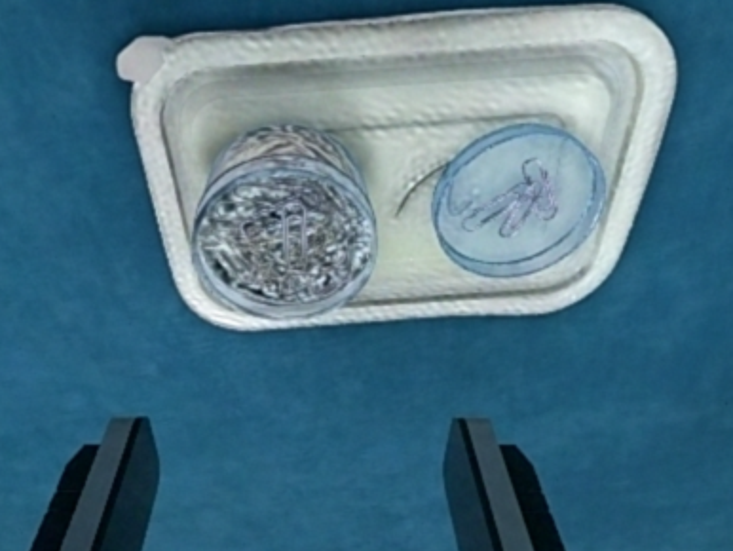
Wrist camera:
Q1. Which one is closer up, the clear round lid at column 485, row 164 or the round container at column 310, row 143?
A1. the round container

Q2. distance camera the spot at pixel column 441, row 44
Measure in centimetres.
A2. about 18.4 centimetres

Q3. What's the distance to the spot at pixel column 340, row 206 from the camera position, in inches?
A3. about 7.3 inches

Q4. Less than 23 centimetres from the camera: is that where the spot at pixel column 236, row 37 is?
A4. yes

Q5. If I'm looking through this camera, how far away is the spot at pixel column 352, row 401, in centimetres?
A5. about 29.4 centimetres

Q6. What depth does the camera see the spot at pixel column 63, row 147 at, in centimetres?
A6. about 19.5 centimetres

